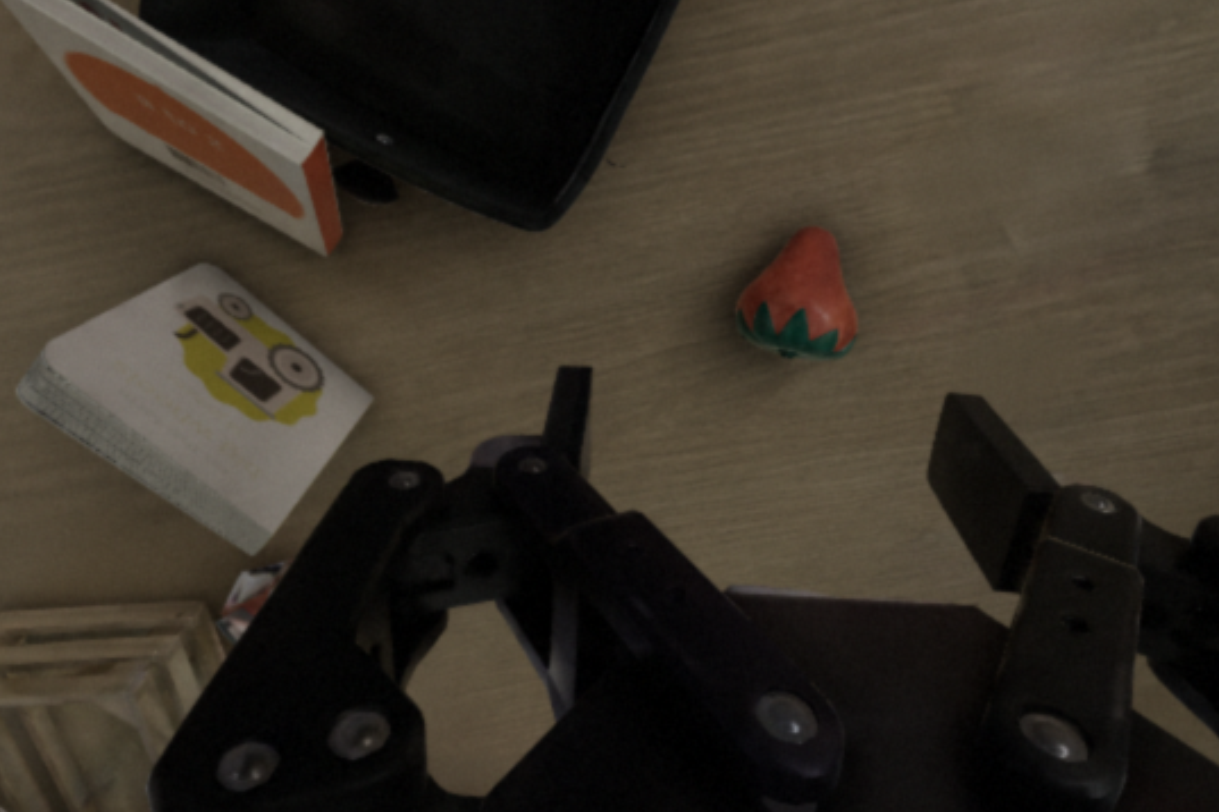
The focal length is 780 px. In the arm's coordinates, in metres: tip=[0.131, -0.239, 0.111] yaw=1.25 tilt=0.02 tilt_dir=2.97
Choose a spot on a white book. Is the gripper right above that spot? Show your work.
White book: pixel (185, 409)
Where the gripper would land: (710, 237)
Offset right in the image ≈ -0.176 m
Offset up in the image ≈ -0.049 m
Image right, in the arm's axes = (cos(yaw), sin(yaw)) = (cos(1.25), sin(1.25)) = (0.315, 0.949)
Image up, in the arm's axes = (-sin(yaw), cos(yaw)) = (-0.949, 0.315)
Move = offset right × image right + offset up × image up = -0.176 × (0.315, 0.949) + (-0.049) × (-0.949, 0.315) = (-0.009, -0.182) m
Target = tip + move = (0.131, -0.239) + (-0.009, -0.182) = (0.122, -0.421) m
Length of the move = √((-0.009)² + (-0.182)²) = 0.182 m
Lined up (within 0.02 m)? 0.182 ≥ 0.02, so no
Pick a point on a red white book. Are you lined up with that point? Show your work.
Red white book: pixel (114, 75)
Where the gripper would land: (710, 237)
Offset right in the image ≈ -0.184 m
Offset up in the image ≈ 0.055 m
Image right, in the arm's axes = (cos(yaw), sin(yaw)) = (cos(1.25), sin(1.25)) = (0.315, 0.949)
Image up, in the arm's axes = (-sin(yaw), cos(yaw)) = (-0.949, 0.315)
Move = offset right × image right + offset up × image up = -0.184 × (0.315, 0.949) + 0.055 × (-0.949, 0.315) = (-0.110, -0.157) m
Target = tip + move = (0.131, -0.239) + (-0.110, -0.157) = (0.021, -0.396) m
Length of the move = √((-0.110)² + (-0.157)²) = 0.192 m
Lined up (within 0.02 m)? 0.192 ≥ 0.02, so no
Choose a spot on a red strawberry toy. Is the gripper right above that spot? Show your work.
Red strawberry toy: pixel (777, 316)
Where the gripper would land: (710, 237)
Offset right in the image ≈ 0.022 m
Offset up in the image ≈ -0.017 m
Image right, in the arm's axes = (cos(yaw), sin(yaw)) = (cos(1.25), sin(1.25)) = (0.315, 0.949)
Image up, in the arm's axes = (-sin(yaw), cos(yaw)) = (-0.949, 0.315)
Move = offset right × image right + offset up × image up = 0.022 × (0.315, 0.949) + (-0.017) × (-0.949, 0.315) = (0.023, 0.016) m
Target = tip + move = (0.131, -0.239) + (0.023, 0.016) = (0.154, -0.223) m
Length of the move = √(0.023² + 0.016²) = 0.028 m
Lined up (within 0.02 m)? 0.028 ≥ 0.02, so no
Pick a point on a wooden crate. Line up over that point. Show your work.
Wooden crate: pixel (155, 670)
Where the gripper would land: (710, 237)
Offset right in the image ≈ -0.235 m
Offset up in the image ≈ -0.206 m
Image right, in the arm's axes = (cos(yaw), sin(yaw)) = (cos(1.25), sin(1.25)) = (0.315, 0.949)
Image up, in the arm's axes = (-sin(yaw), cos(yaw)) = (-0.949, 0.315)
Move = offset right × image right + offset up × image up = -0.235 × (0.315, 0.949) + (-0.206) × (-0.949, 0.315) = (0.121, -0.288) m
Target = tip + move = (0.131, -0.239) + (0.121, -0.288) = (0.252, -0.527) m
Length of the move = √(0.121² + (-0.288)²) = 0.312 m
Lined up to begin with (within 0.02 m)? 0.312 ≥ 0.02, so no
